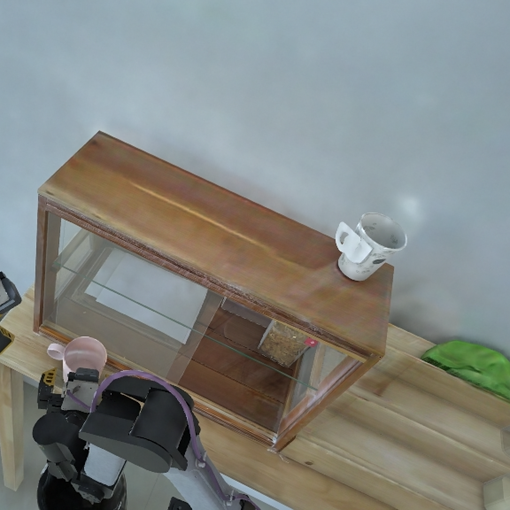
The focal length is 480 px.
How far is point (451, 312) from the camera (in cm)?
98.9
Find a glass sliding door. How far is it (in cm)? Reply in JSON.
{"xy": [190, 341], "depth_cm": 86.7}
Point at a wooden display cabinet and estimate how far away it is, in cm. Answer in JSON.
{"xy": [119, 187], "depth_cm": 78.0}
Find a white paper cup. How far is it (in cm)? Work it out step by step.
Pixel: (365, 254)
Edges: (338, 263), (392, 218)
Apparent span = √((392 − 338)² + (263 − 218)²) = 70 px
True span ≈ 10.7 cm
Depth = focal length × true span / apparent span = 480 × 10.7 / 70 = 73.4 cm
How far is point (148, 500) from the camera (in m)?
1.798
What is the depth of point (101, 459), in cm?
70.8
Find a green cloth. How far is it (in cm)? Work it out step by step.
Pixel: (467, 364)
Edges: (470, 382), (486, 347)
Apparent span = √((486 − 470)² + (382 − 347)²) = 38 px
True span ≈ 7.9 cm
Depth = focal length × true span / apparent span = 480 × 7.9 / 38 = 99.8 cm
